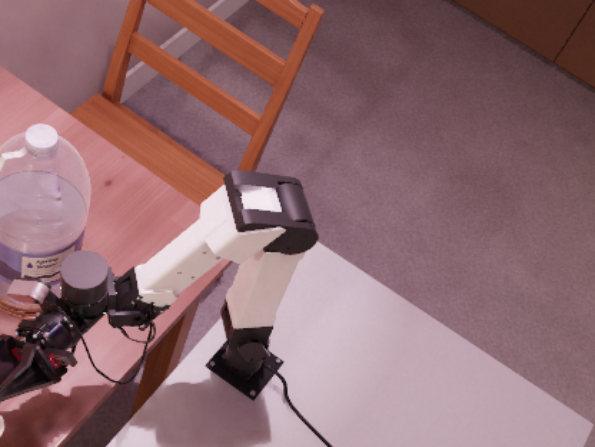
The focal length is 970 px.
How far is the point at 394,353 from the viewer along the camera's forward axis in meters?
1.63

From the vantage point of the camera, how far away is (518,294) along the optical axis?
2806mm

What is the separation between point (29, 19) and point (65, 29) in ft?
0.57

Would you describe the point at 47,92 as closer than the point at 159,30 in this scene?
Yes

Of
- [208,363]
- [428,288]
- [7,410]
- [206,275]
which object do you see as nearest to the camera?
[7,410]

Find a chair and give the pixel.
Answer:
(176, 164)

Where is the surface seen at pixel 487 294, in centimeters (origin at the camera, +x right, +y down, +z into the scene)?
(53.6, 20.1, 277.5)

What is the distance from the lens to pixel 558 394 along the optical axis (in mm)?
2633

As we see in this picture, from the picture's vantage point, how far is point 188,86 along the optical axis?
212.9 centimetres

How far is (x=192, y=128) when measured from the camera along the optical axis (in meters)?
2.86

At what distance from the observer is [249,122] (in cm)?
209.5

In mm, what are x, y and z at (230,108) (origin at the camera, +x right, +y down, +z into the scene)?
(-144, -249, 2100)

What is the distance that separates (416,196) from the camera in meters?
2.93

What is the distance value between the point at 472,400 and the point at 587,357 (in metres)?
1.24

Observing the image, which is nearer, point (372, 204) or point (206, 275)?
point (206, 275)

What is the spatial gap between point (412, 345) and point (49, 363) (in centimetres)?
67.4

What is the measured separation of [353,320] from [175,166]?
0.70 meters

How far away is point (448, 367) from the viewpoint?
1641 mm
